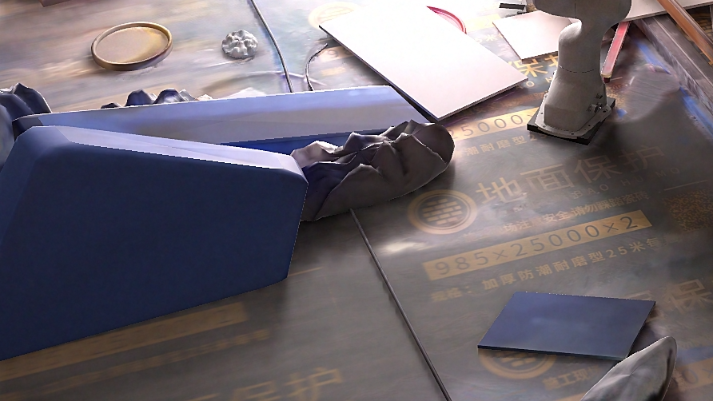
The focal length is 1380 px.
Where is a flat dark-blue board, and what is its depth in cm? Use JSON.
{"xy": [543, 326], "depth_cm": 303.5}
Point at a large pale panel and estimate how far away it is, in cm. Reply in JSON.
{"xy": [444, 61], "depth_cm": 389.2}
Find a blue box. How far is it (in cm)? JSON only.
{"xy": [115, 220], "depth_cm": 313.3}
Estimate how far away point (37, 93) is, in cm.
360.5
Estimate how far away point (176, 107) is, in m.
3.52
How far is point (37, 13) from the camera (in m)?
4.27
